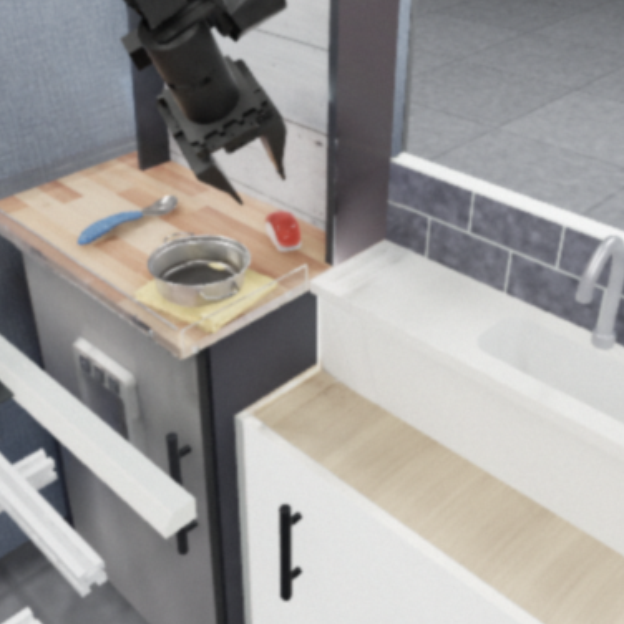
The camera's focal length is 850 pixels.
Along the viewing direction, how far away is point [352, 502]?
about 30.8 in
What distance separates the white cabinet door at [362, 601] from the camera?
about 33.1 in
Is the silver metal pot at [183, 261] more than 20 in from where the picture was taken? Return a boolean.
true
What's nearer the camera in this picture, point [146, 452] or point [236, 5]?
point [236, 5]
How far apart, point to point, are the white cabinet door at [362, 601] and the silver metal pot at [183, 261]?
about 14.8 in
